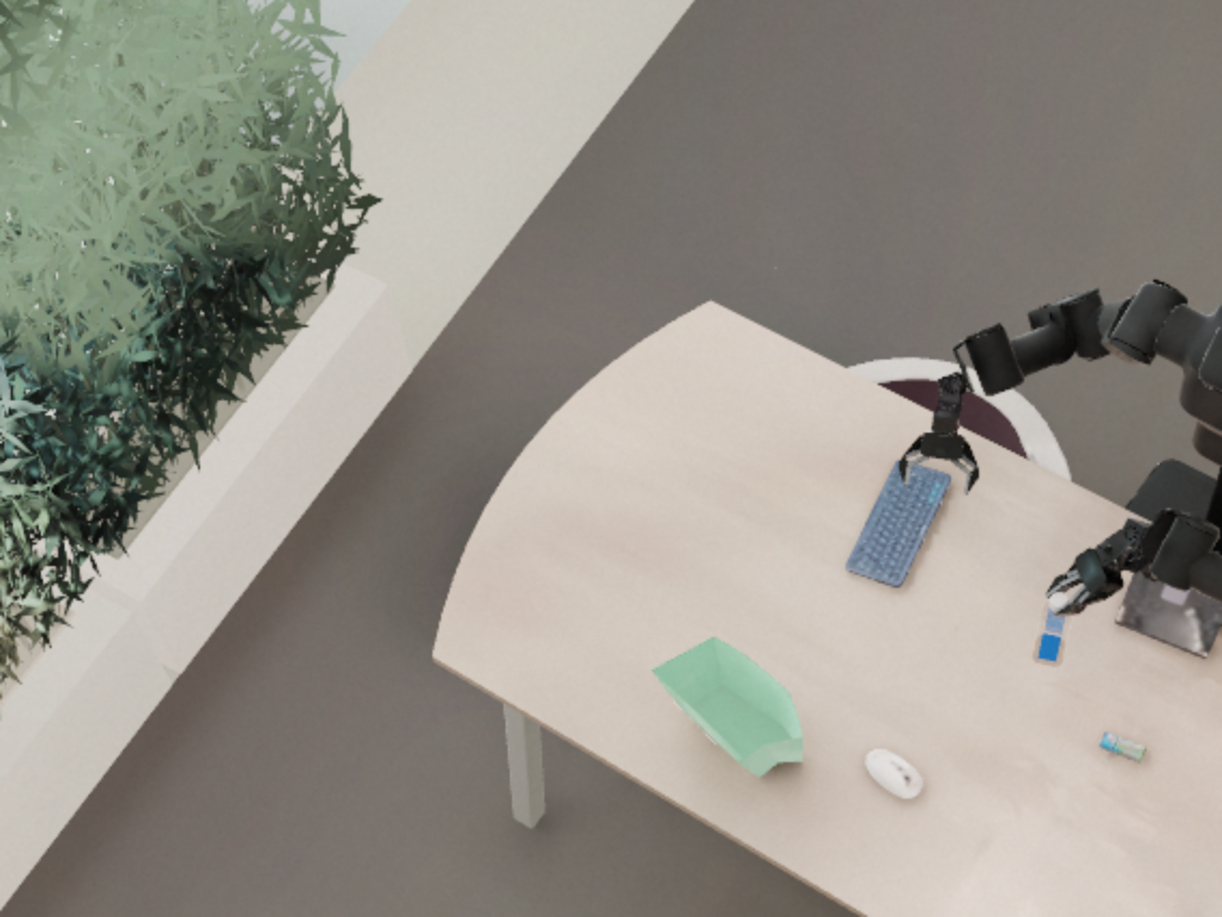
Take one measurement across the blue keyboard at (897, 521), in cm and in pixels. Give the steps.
Actual size ≈ 12.0 cm
Edge pixels: (871, 509), (925, 535)
Apparent size = √((925 − 871)² + (535 − 509)²) = 60 px
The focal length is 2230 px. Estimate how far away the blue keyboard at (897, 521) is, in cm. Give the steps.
Distance = focal length × actual size / apparent size = 2230 × 12.0 / 60 = 446.0 cm
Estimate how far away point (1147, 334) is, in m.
3.964
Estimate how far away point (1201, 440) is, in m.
4.133
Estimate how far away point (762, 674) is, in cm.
407.7
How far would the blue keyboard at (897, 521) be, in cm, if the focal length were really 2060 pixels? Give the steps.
Distance = focal length × actual size / apparent size = 2060 × 12.0 / 60 = 412.0 cm
